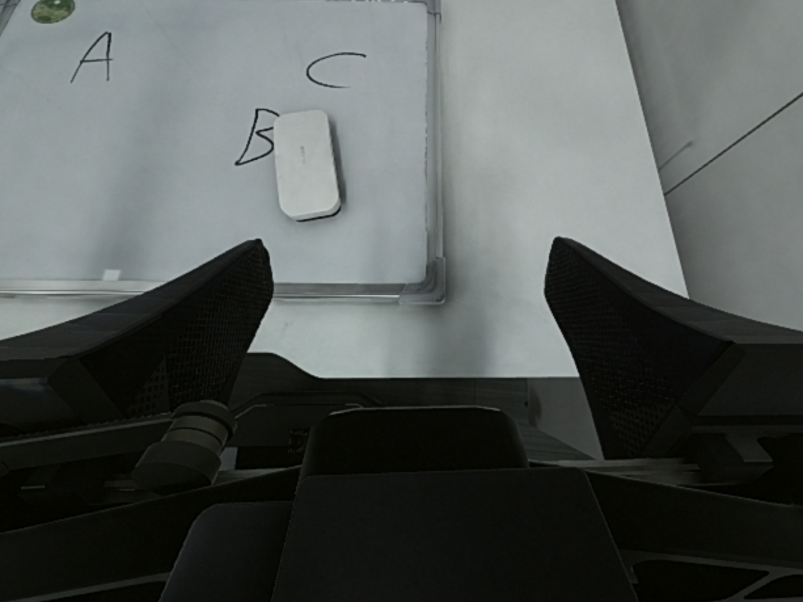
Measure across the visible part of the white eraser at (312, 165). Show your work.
Real size ~ 6.1 cm
Endpoints: (276, 170), (335, 162)
Size in pixels = sqrt((335 - 276)**2 + (170 - 162)**2) = 60 px
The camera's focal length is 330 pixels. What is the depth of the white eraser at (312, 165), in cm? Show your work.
Distance = focal length * real size / size in pixels = 330 * 6.1 / 60 = 33.5 cm
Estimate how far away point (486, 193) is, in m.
0.394
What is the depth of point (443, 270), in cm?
34.3
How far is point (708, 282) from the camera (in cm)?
37.3
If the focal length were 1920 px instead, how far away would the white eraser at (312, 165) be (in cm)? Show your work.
Distance = focal length * real size / size in pixels = 1920 * 6.1 / 60 = 195.2 cm
